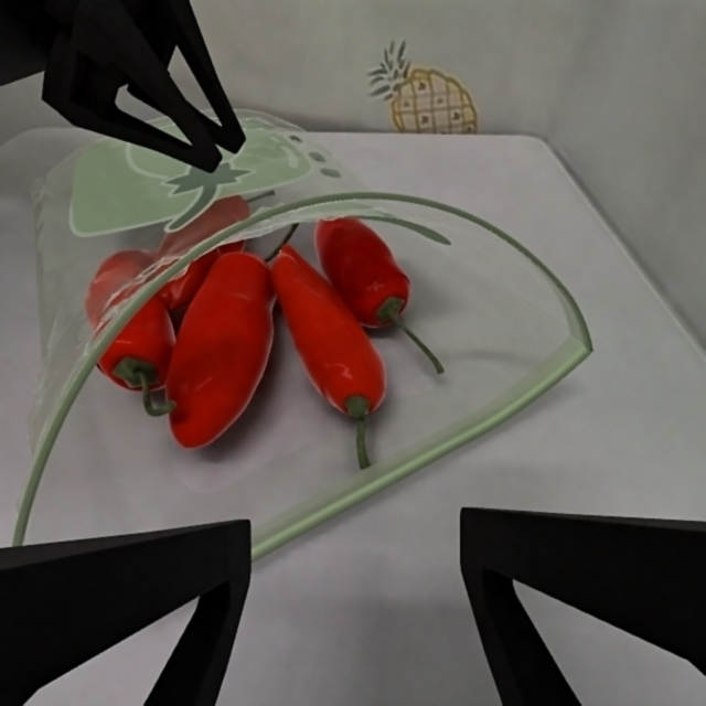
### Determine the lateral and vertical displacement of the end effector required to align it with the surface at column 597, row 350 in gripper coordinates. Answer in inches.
right 5.8 inches, up 1.7 inches

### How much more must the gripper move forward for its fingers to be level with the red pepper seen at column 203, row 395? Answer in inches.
roughly 2.9 inches

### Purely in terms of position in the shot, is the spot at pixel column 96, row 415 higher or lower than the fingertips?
higher

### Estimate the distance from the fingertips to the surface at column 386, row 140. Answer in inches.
roughly 17.6 inches

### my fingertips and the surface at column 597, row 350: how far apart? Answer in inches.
roughly 8.3 inches

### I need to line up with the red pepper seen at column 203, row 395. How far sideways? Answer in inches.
left 2.5 inches

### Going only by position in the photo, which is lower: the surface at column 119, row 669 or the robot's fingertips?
the surface at column 119, row 669

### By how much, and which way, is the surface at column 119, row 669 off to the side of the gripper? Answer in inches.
left 3.3 inches

